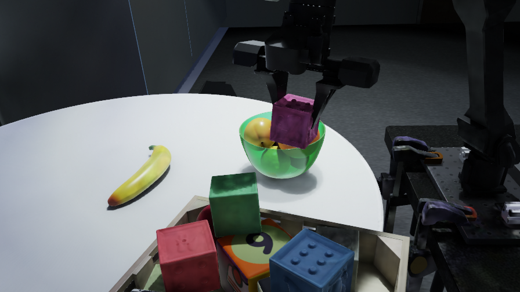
Question: Does a 3.1 centimeters opening suffice to grasp the green cube near 224,196 across its width?
A: Yes
B: No
Answer: B

Question: So how far away from us is the pink cube near 294,117 in this picture?
A: 27.8 centimeters
B: 97.3 centimeters
C: 52.0 centimeters
D: 14.8 centimeters
Answer: C

Question: Which is nearer to us in this shot, the red toy near 201,274 or the yellow banana near 136,183?
A: the yellow banana
B: the red toy
Answer: B

